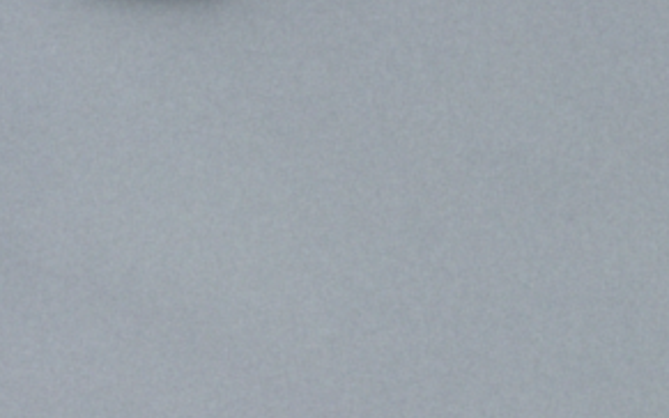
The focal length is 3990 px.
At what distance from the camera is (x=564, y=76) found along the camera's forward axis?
0.670 metres

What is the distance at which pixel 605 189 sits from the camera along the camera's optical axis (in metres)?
0.654

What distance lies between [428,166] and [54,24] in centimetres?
7.0

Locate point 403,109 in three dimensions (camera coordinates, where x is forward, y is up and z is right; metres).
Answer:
(0.663, 0.017, 0.011)

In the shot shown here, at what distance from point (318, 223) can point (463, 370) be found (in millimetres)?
38

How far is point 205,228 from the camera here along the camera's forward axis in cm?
64.5

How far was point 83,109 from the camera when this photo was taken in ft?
2.168

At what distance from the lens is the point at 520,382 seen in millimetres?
626

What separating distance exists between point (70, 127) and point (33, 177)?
0.013 m

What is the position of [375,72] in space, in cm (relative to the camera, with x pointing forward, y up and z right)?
(66.9, 2.3, 0.7)

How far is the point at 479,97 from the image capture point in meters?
0.666

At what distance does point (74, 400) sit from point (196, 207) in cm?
4.4

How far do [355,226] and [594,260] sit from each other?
39 mm

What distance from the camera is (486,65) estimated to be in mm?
671

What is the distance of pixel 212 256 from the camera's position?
0.641 m

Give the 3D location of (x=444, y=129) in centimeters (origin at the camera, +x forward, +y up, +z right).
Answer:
(66.1, 1.3, 1.8)

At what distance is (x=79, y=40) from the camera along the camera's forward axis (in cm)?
67.1
